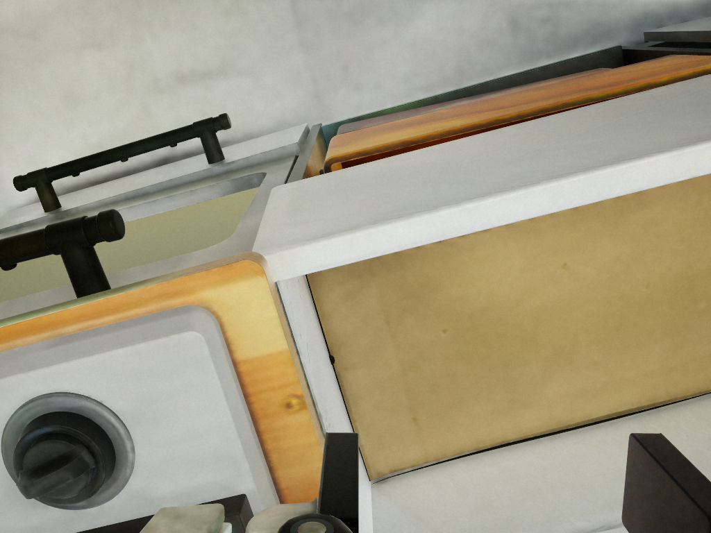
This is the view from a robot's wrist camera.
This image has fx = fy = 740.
Q1. camera to the stove knob distance pls
A. 47.8cm
B. 27.0cm
C. 84.7cm
D. 15.2cm
A1. B

Q2. Which is closer to the manipulator's fingertips, the surface at [360, 413] or the surface at [164, 354]?
A. the surface at [360, 413]
B. the surface at [164, 354]
A2. B

Q3. Fingertips: closer than 10cm to the surface at [596, 322]?
A. No
B. Yes
A3. A

Q4. lateral delta fingertips to the stove knob
A. 13.4cm to the right
B. 13.4cm to the left
A4. B

